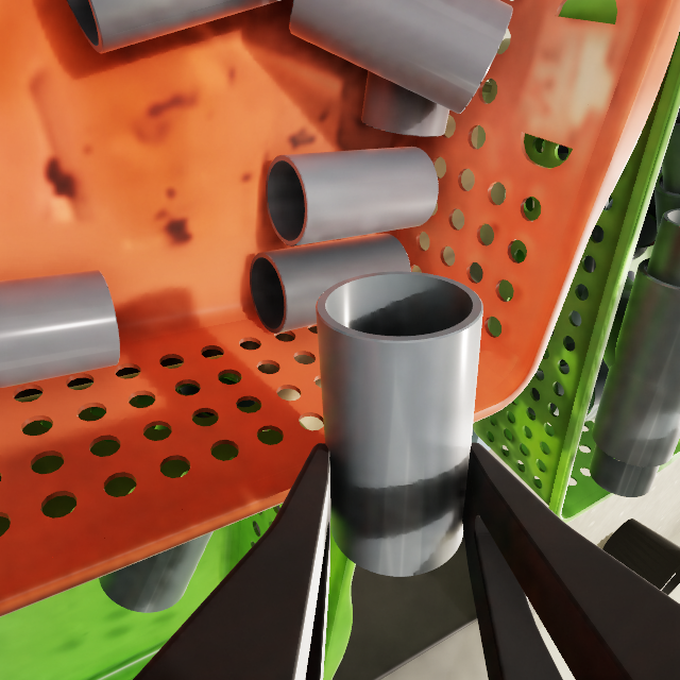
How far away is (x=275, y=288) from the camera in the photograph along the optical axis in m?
0.224

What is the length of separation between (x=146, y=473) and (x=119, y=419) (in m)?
0.023

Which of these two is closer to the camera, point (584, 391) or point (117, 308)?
point (117, 308)

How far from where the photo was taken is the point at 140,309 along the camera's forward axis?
200 mm

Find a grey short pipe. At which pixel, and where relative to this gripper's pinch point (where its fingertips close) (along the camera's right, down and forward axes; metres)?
(375, 409), offset (-0.006, -0.015, -0.024)

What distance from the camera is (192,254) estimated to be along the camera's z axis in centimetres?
20.0

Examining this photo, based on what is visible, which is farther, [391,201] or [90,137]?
[391,201]

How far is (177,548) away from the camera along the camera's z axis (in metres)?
0.218

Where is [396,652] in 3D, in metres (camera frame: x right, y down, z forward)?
(0.046, 0.253, 0.452)

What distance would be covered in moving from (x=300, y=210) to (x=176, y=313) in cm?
6.0

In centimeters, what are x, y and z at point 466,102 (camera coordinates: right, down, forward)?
(3.6, -6.8, 16.0)

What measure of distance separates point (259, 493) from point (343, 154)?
11.7 centimetres

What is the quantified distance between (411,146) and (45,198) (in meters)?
0.134

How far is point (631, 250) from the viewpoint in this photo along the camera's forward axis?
0.767 ft

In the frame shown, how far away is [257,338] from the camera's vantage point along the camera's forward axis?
21.0 cm

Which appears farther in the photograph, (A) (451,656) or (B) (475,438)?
(B) (475,438)

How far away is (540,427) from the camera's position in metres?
0.323

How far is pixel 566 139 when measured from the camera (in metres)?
0.168
